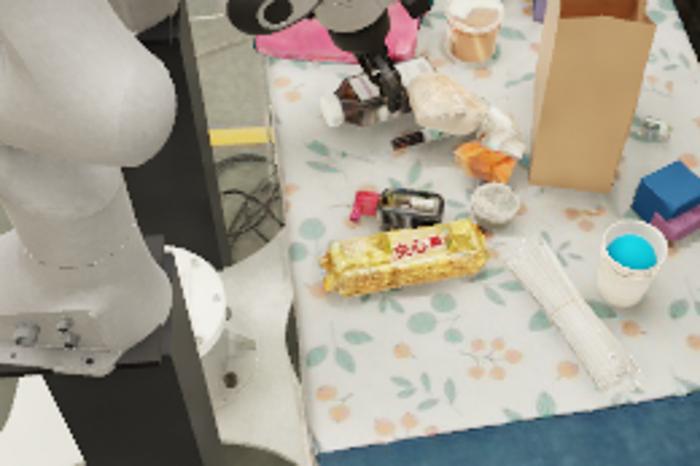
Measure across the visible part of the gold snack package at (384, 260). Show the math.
Physical size ~ 19.2 cm
Opposite edges: (320, 273), (484, 242)
Size in pixels = sqrt((484 - 320)**2 + (273 - 242)**2) = 167 px
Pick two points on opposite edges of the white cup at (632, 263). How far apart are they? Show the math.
Physical size ~ 9.6 cm
Opposite edges: (632, 220), (632, 304)
Size in pixels = 304 - 220 = 84 px
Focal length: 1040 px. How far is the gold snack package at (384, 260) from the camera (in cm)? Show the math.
Distance from the camera = focal length * physical size / size in pixels = 1040 * 19.2 / 167 = 119.6 cm
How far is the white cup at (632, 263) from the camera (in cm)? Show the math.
Distance from the camera = focal length * physical size / size in pixels = 1040 * 9.6 / 84 = 118.9 cm
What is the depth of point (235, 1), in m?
1.06
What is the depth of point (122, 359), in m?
1.11
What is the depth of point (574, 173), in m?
1.30
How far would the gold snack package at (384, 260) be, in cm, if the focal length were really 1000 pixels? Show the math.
Distance from the camera = focal length * physical size / size in pixels = 1000 * 19.2 / 167 = 115.0 cm
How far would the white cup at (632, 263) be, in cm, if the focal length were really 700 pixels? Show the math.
Distance from the camera = focal length * physical size / size in pixels = 700 * 9.6 / 84 = 80.0 cm
